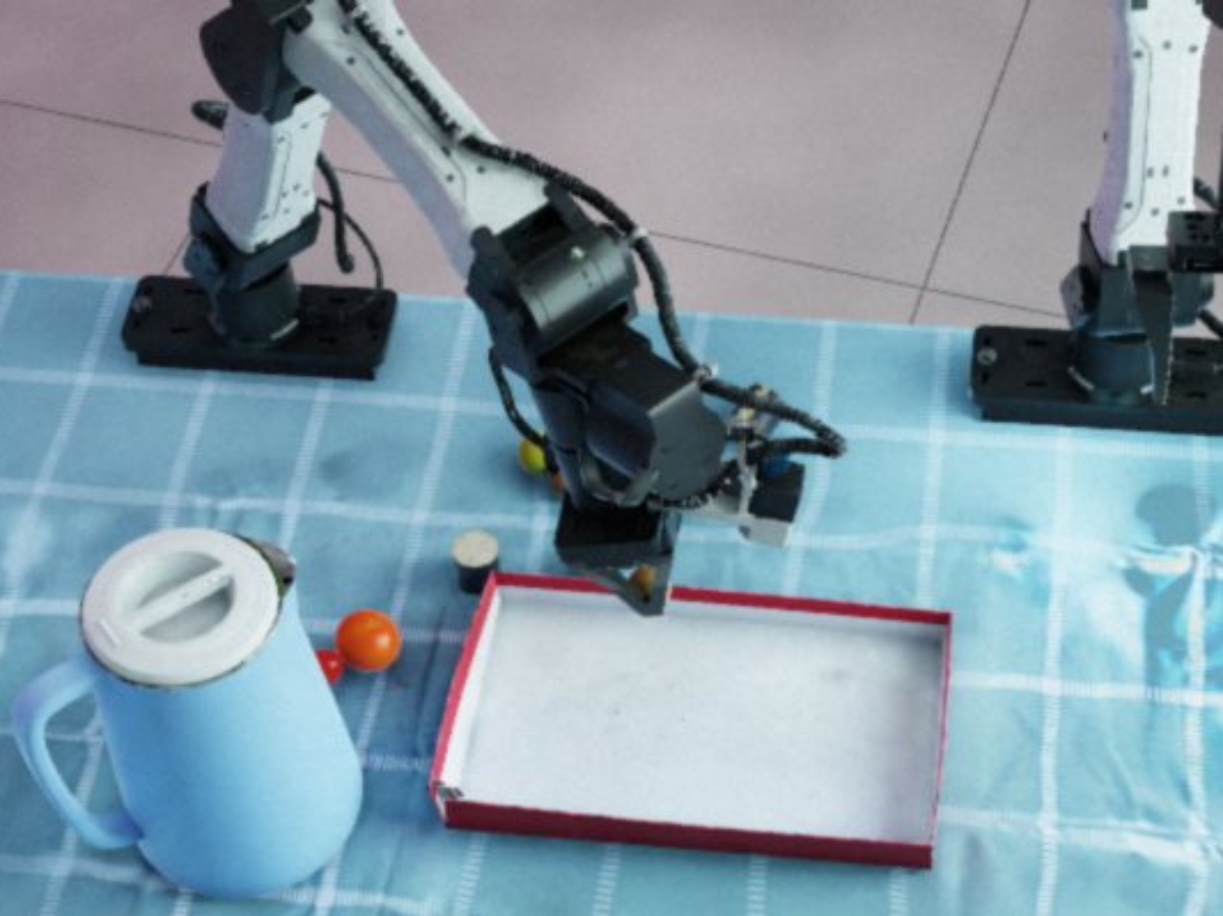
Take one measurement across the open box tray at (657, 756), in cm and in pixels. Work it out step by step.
Real size ~ 32.3 cm
Opposite edges: (447, 697), (945, 739)
Apparent size = sqrt((945 - 447)**2 + (739 - 697)**2) = 500 px
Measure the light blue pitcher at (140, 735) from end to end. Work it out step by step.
Real size ~ 18.3 cm
Opposite edges: (30, 770), (323, 677)
Apparent size = sqrt((323 - 30)**2 + (770 - 677)**2) = 307 px
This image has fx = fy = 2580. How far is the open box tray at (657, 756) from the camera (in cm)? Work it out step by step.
Distance = focal length * real size / apparent size = 2580 * 32.3 / 500 = 166.7 cm
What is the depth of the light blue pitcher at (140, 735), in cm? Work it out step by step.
Distance = focal length * real size / apparent size = 2580 * 18.3 / 307 = 153.8 cm
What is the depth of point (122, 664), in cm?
146.9
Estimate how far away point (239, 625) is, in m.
1.480
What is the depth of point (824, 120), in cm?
292.1
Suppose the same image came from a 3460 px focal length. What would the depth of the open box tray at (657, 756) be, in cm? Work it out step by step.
Distance = focal length * real size / apparent size = 3460 * 32.3 / 500 = 223.5 cm
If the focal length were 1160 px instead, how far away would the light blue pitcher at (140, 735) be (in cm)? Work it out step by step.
Distance = focal length * real size / apparent size = 1160 * 18.3 / 307 = 69.1 cm
